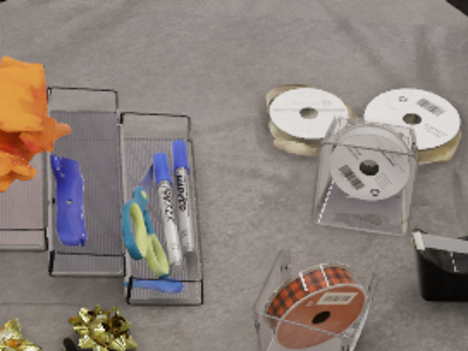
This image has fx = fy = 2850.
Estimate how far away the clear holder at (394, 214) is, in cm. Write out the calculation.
True size ~ 11.4 cm
Opposite edges: (358, 230), (374, 118)
Size in the image = sqrt((374 - 358)**2 + (230 - 118)**2) = 113 px
Distance from the camera = focal length * true size / size in the image = 2850 * 11.4 / 113 = 287.5 cm
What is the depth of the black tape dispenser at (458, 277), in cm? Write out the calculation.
True size ~ 6.5 cm
Opposite edges: (458, 237), (458, 302)
Size in the image = 302 - 237 = 65 px
Distance from the camera = focal length * true size / size in the image = 2850 * 6.5 / 65 = 285.0 cm
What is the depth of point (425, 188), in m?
2.937
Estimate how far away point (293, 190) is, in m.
2.932
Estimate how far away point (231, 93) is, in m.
3.050
